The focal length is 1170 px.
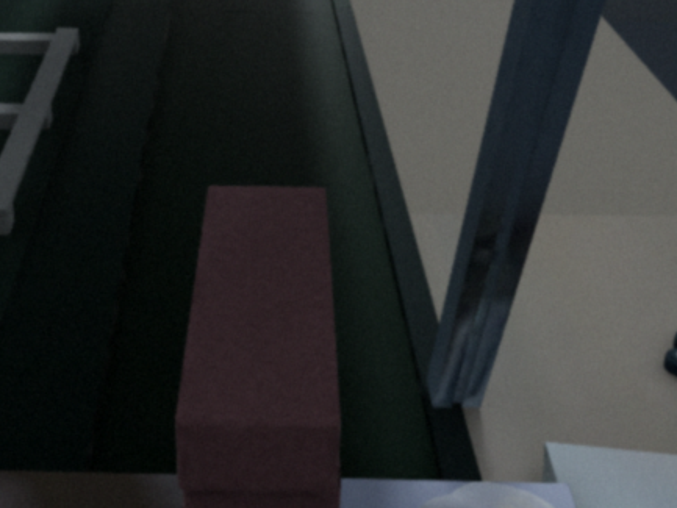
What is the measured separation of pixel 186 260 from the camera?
107.8cm

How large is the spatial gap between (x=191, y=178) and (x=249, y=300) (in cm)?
88.7

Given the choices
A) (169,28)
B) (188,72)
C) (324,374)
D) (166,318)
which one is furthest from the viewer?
(169,28)

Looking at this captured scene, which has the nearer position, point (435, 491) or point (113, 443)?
point (435, 491)

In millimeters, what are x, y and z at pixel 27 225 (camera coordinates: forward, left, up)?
(1107, 297, 27)

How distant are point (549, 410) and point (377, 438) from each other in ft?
0.44

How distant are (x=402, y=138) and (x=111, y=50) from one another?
1.520 feet

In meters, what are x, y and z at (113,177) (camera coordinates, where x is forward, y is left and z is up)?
(1.212, 0.235, 0.080)

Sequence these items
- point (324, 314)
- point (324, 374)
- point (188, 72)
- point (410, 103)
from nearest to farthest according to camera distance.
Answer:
point (324, 374), point (324, 314), point (410, 103), point (188, 72)

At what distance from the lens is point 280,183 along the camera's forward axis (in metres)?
1.24

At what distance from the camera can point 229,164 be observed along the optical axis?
4.172ft

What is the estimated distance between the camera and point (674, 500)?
0.73 meters

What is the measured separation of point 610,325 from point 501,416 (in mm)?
174

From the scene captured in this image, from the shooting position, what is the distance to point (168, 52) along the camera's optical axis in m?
1.59

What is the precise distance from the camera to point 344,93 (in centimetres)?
148.1

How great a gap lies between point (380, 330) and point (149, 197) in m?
0.33

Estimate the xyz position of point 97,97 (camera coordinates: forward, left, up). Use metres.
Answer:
(1.411, 0.292, 0.189)

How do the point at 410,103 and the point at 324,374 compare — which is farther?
the point at 410,103

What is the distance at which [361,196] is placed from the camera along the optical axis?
3.990 feet

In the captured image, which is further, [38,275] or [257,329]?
[38,275]

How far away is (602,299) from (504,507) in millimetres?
440

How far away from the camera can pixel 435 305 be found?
1008mm

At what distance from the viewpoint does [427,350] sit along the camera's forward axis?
3.105 feet
